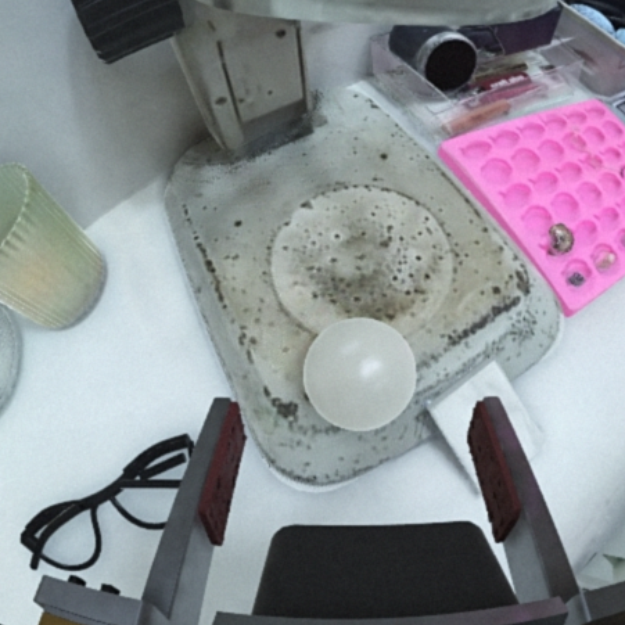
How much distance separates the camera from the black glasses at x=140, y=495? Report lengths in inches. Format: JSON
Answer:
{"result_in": 7.4}
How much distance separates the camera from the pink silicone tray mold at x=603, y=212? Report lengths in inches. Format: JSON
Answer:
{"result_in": 8.9}
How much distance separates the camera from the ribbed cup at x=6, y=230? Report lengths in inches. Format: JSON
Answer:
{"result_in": 8.0}
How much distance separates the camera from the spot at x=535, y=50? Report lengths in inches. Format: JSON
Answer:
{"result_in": 11.7}
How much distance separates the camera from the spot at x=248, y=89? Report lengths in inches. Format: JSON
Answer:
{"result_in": 8.0}
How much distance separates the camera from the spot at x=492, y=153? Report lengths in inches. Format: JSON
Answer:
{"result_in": 9.8}
